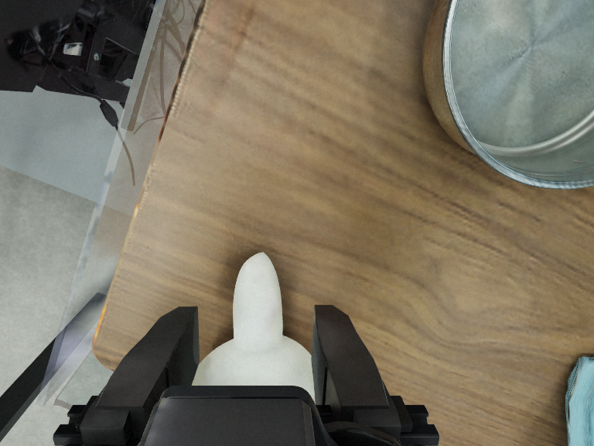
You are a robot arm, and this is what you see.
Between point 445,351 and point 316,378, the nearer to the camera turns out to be point 316,378.
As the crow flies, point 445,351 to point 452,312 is 2.4 centimeters.
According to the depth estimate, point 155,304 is 16.6 centimeters from the camera.
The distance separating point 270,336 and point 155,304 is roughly 6.2 centimeters.
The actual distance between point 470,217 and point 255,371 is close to 11.9 centimeters.
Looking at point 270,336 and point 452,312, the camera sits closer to point 270,336.
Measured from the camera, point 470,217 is 16.5 centimeters away.
